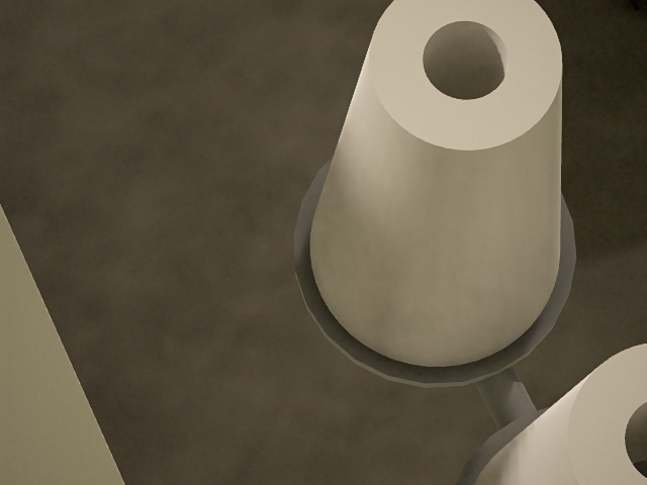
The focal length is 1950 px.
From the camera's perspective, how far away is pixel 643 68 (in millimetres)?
1533

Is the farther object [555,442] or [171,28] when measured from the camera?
[171,28]

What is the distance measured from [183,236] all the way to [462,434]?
0.260 m

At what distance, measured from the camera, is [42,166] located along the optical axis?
1509mm

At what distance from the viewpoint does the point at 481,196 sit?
37.6 cm

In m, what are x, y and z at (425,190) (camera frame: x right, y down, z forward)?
(0.020, -0.010, 0.376)

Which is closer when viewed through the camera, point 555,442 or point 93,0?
point 555,442

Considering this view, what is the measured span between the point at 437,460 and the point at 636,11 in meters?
0.398

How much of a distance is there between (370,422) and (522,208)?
106.3cm

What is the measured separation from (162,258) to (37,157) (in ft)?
0.421

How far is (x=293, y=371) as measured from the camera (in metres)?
1.456

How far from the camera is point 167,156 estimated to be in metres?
1.511

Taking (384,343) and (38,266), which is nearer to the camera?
(384,343)

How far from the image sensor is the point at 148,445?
1439 millimetres

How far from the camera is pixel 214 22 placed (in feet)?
5.074

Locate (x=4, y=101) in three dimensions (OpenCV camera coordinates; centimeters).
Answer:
(-24.9, -11.0, 152.6)

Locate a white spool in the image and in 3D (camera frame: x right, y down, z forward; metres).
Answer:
(432, 250), at (0.022, 0.002, 0.399)

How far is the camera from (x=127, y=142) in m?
1.515
